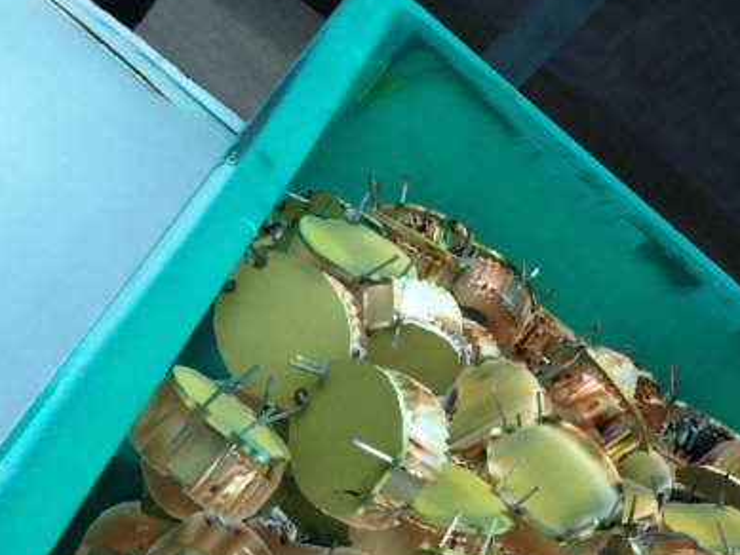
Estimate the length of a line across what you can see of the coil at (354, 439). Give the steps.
Real span ≈ 3.0 cm
Opposite edges: (322, 511), (388, 367)
Span in the image = √((388 − 322)² + (511 − 367)²) = 158 px
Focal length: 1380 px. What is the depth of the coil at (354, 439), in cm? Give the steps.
Distance from the camera = focal length × real span / span in the image = 1380 × 3.0 / 158 = 26.2 cm
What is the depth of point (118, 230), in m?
0.376
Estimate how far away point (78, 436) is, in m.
0.215
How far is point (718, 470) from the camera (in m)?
0.354
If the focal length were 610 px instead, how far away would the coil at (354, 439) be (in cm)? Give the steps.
Distance from the camera = focal length × real span / span in the image = 610 × 3.0 / 158 = 11.6 cm
